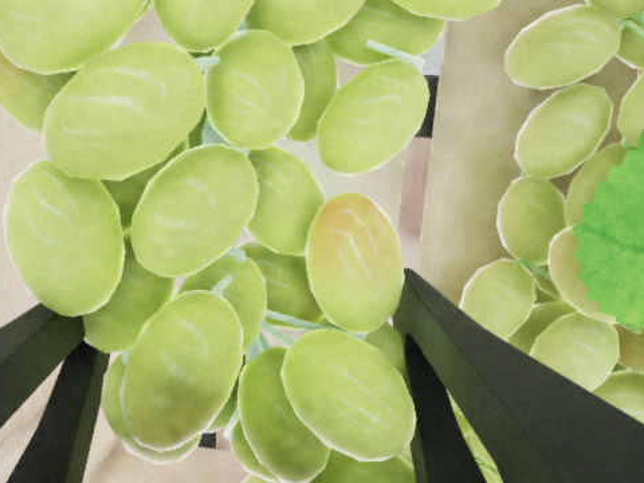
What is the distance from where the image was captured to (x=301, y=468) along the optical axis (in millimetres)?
109

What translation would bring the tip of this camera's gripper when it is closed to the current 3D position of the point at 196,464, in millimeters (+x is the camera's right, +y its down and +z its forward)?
(-33, 76, 84)

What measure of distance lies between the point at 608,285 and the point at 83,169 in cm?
11.2

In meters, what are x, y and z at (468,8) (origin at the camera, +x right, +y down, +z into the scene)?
(0.027, -0.043, 0.103)

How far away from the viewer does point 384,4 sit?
0.112m

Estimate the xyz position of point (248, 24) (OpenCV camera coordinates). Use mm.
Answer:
(-14, -42, 105)

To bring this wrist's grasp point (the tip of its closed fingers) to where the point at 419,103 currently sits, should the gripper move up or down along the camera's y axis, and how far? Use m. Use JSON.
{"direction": "up", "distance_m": 0.039}

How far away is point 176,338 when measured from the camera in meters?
0.088

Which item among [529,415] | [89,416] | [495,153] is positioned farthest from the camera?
[495,153]

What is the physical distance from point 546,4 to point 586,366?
0.376 feet

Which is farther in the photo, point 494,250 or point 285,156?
point 494,250

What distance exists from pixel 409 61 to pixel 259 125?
0.039 meters

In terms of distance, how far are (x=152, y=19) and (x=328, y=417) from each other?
0.513 ft

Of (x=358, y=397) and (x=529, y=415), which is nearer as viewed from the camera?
(x=529, y=415)

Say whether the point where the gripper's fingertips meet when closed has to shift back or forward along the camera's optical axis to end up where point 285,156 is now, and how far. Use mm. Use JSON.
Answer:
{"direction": "back", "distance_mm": 18}

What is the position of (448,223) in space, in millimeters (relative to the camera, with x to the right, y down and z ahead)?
(45, -6, 200)

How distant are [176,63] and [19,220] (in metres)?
0.035

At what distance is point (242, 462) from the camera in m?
0.124

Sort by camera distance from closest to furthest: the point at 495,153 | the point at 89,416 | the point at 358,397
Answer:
the point at 358,397
the point at 89,416
the point at 495,153

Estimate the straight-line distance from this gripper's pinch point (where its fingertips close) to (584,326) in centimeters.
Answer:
8.6

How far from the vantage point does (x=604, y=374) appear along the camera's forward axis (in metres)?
0.147

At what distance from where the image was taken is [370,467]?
0.114m

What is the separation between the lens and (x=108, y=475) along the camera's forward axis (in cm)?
20.1

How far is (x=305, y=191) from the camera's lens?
0.364 feet

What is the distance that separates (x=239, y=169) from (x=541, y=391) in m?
0.059

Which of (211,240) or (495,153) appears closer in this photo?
(211,240)

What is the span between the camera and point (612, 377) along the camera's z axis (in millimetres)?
159
